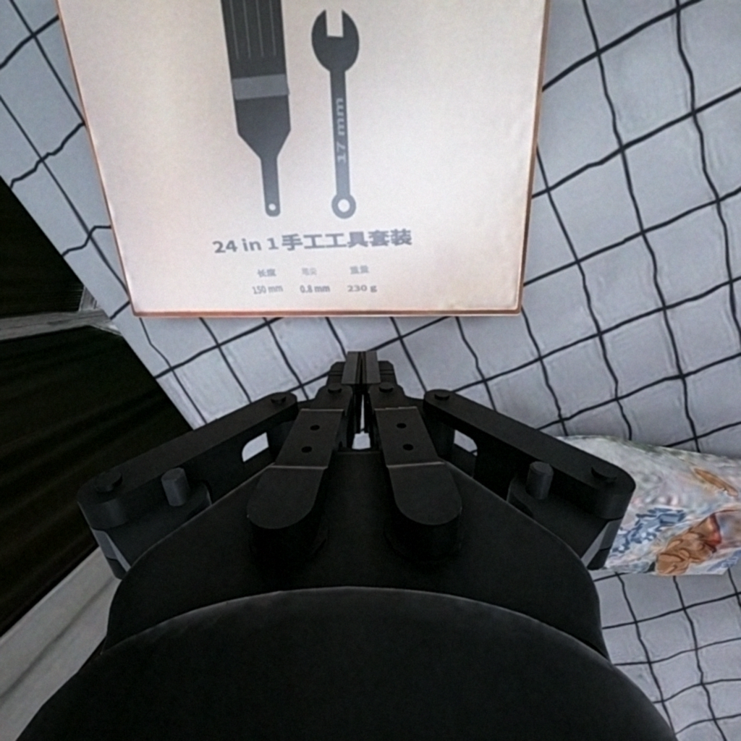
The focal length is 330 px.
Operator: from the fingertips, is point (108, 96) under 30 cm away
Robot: Yes
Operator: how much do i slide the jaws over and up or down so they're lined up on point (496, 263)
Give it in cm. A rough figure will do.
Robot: 6 to the right and 5 up
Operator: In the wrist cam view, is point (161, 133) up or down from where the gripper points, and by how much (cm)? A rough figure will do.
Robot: 10 up
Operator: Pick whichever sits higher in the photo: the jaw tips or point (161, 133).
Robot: Point (161, 133)
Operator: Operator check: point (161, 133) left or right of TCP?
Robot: left
